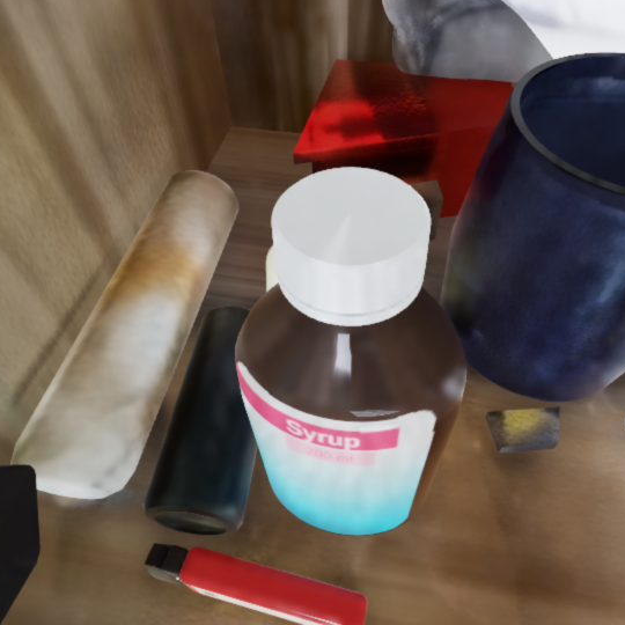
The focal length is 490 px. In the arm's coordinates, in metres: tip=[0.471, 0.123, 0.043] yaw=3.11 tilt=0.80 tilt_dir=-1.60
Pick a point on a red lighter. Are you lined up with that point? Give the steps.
Red lighter: pixel (221, 581)
Where the gripper would land if it went straight down: (343, 621)
Offset right in the picture ~ -0.039 m
Offset up in the picture ~ 0.011 m
Picture right, in the arm's axes = (cos(yaw), sin(yaw)) = (cos(3.11), sin(3.11)) = (-1.000, 0.032)
Picture up, in the arm's axes = (-sin(yaw), cos(yaw)) = (-0.032, -1.000)
Move = offset right * picture right + offset up * picture up = -0.039 * (-1.000, 0.032) + 0.011 * (-0.032, -1.000) = (0.039, -0.012) m
Goal = tip + move = (0.471, 0.123) + (0.039, -0.012) = (0.510, 0.111) m
Length of the move = sqrt(0.039**2 + (-0.012)**2) = 0.041 m
Lined up (within 0.02 m)? 0.041 >= 0.02, so no
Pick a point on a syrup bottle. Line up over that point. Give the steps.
Syrup bottle: pixel (361, 438)
Where the gripper would land if it went straight down: (343, 621)
Offset right in the picture ~ 0.005 m
Offset up in the picture ~ 0.030 m
Picture right, in the arm's axes = (cos(yaw), sin(yaw)) = (cos(3.11), sin(3.11)) = (-1.000, 0.032)
Picture up, in the arm's axes = (-sin(yaw), cos(yaw)) = (-0.032, -1.000)
Move = offset right * picture right + offset up * picture up = 0.005 * (-1.000, 0.032) + 0.030 * (-0.032, -1.000) = (-0.006, -0.030) m
Goal = tip + move = (0.471, 0.123) + (-0.006, -0.030) = (0.465, 0.093) m
Length of the move = sqrt((-0.006)**2 + (-0.030)**2) = 0.031 m
Lined up before moving (within 0.02 m)? 0.031 >= 0.02, so no
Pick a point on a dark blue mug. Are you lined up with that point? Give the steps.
Dark blue mug: pixel (582, 156)
Where the gripper would land if it went straight down: (343, 621)
Offset right in the picture ~ 0.106 m
Offset up in the picture ~ 0.162 m
Picture right, in the arm's axes = (cos(yaw), sin(yaw)) = (cos(3.11), sin(3.11)) = (-1.000, 0.032)
Picture up, in the arm's axes = (-sin(yaw), cos(yaw)) = (-0.032, -1.000)
Move = offset right * picture right + offset up * picture up = 0.106 * (-1.000, 0.032) + 0.162 * (-0.032, -1.000) = (-0.111, -0.159) m
Goal = tip + move = (0.471, 0.123) + (-0.111, -0.159) = (0.360, -0.036) m
Length of the move = sqrt((-0.111)**2 + (-0.159)**2) = 0.194 m
Lined up (within 0.02 m)? 0.194 >= 0.02, so no
